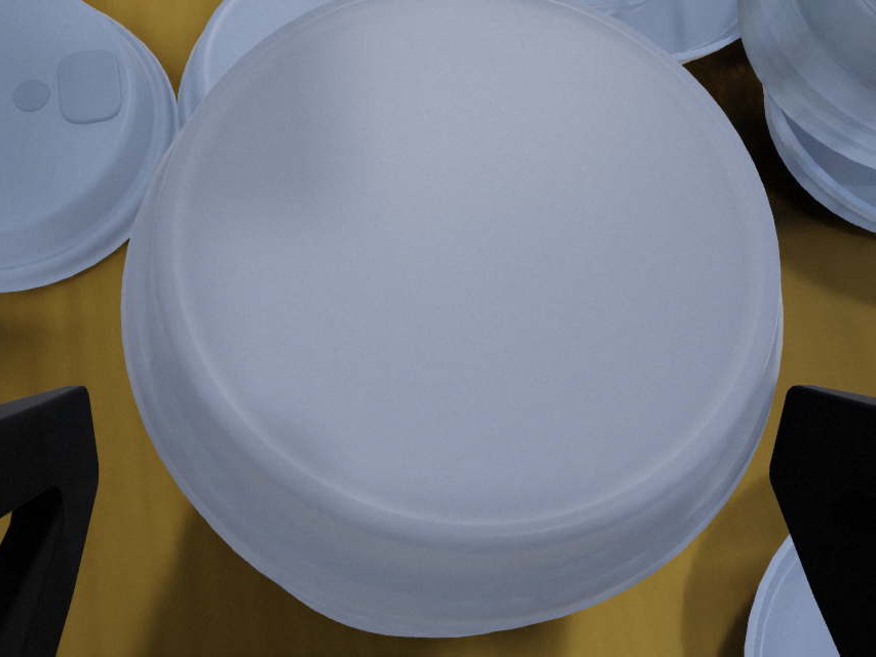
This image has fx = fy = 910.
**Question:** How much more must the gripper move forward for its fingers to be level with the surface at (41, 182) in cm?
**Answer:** 10.2

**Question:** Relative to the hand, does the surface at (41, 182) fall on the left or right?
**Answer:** left

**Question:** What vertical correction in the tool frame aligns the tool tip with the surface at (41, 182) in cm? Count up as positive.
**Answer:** 0.4

